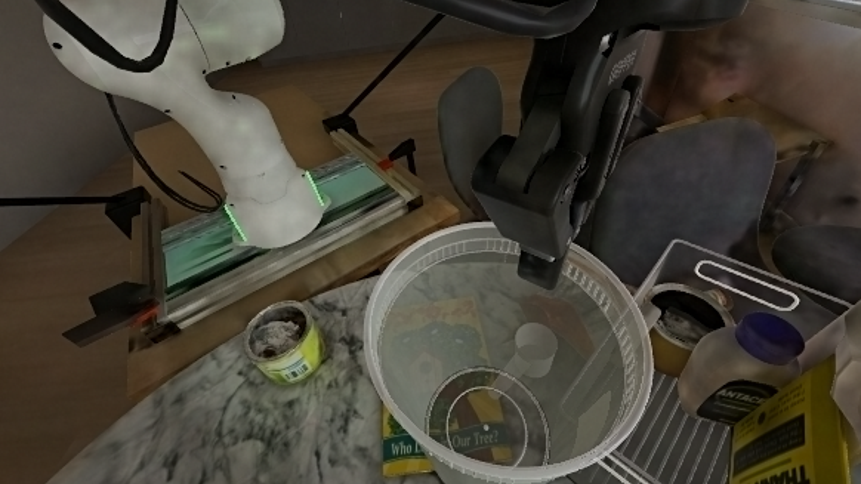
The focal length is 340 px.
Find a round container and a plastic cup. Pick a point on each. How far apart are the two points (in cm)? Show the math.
Round container: pixel (258, 332), depth ≈ 43.3 cm
Plastic cup: pixel (457, 293), depth ≈ 21.1 cm
Offset across the image ≈ 25.8 cm
Depth offset = 43.3 − 21.1 = 22.2 cm
Distance = √(offset across the image² + depth offset²) = √(25.8² + 22.2²) = 34.0 cm
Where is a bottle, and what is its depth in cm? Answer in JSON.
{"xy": [713, 366], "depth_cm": 29.5}
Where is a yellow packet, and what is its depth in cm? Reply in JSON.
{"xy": [778, 472], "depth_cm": 24.0}
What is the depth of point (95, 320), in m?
0.503
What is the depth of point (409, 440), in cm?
35.8
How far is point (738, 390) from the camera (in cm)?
29.4
